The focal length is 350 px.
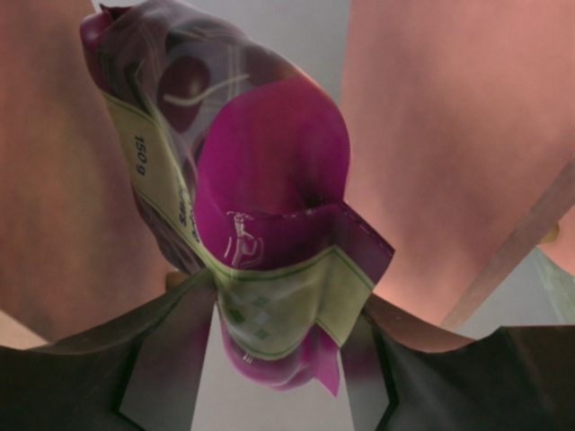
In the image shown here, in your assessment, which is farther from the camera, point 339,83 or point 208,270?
point 339,83

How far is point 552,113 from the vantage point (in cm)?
9.3

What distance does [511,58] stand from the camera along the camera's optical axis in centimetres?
10.4

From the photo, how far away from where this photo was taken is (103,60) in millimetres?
125

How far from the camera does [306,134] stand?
9.1 centimetres

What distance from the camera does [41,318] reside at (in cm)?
10.9

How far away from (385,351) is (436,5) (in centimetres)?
13.0

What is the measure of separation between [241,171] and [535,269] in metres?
0.399

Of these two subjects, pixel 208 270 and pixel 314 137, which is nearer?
pixel 314 137

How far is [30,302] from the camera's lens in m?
0.105

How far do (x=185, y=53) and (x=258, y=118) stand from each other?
33 millimetres

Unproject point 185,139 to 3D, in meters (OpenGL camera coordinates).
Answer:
(-0.028, 0.021, -0.098)

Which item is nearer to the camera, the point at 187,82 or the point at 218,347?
the point at 187,82

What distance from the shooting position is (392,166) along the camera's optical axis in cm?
19.8

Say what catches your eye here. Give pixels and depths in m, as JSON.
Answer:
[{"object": "purple grape candy bag", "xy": [252, 171], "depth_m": 0.083}]

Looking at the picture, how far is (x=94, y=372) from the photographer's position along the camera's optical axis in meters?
0.062

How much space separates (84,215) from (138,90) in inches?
2.38

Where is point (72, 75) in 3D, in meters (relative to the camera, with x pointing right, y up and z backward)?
(-0.096, 0.063, -0.157)
